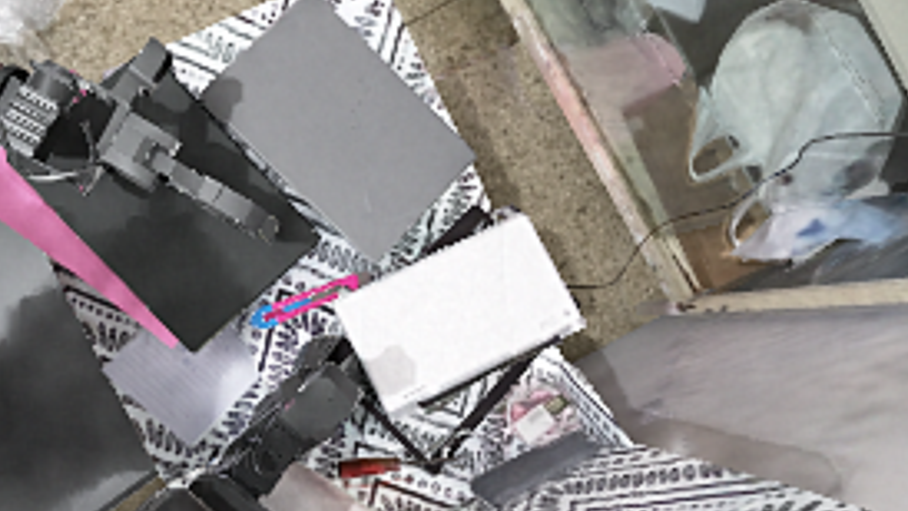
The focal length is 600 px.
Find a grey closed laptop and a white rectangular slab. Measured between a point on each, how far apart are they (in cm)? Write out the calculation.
Grey closed laptop: at (389, 157), depth ≈ 83.4 cm
White rectangular slab: at (422, 340), depth ≈ 83.3 cm
Offset across the image ≈ 25.6 cm
Depth offset = 83.4 − 83.3 = 0.1 cm
Straight-line distance = √(offset across the image² + depth offset²) = √(25.6² + 0.1²) = 25.6 cm
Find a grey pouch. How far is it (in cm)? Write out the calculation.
Pixel: (502, 486)
Opposite edges: (477, 496), (592, 438)
Size in pixels = √((592 − 477)² + (496 − 438)²) = 129 px
True size ≈ 17.6 cm
Depth = focal length × true size ÷ size in pixels = 600 × 17.6 ÷ 129 = 81.9 cm
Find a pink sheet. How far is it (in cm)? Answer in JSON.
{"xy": [1, 197], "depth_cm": 74.7}
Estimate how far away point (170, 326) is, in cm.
76.2
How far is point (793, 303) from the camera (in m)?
1.17
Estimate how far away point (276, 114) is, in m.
0.81
